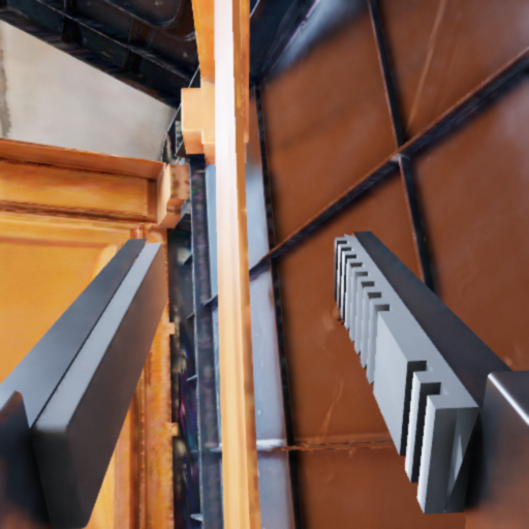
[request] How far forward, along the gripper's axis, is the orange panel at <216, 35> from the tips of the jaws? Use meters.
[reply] It's 0.084 m.
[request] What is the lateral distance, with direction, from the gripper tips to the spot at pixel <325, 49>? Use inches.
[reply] It comes to 1.7 in right.
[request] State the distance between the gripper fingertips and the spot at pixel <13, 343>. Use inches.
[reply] My estimate: 13.4 in.
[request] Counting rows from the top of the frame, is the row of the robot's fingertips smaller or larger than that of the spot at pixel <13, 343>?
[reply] The row number is smaller for the robot's fingertips.
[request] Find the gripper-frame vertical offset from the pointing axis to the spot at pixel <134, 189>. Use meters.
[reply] For the arm to point straight at the spot at pixel <134, 189>, its up/down shift in the gripper's frame is 0.059 m down.
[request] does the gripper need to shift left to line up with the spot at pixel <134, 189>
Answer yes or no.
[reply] Yes.
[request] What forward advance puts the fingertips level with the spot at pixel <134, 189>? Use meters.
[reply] Close to 0.374 m.
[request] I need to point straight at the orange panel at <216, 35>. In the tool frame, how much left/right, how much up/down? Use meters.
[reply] The gripper should go 0.010 m left and 0.047 m up.
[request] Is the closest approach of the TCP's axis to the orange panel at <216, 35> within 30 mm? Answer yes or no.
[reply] No.
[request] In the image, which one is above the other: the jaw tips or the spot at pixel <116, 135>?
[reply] In the image, the spot at pixel <116, 135> is above the jaw tips.
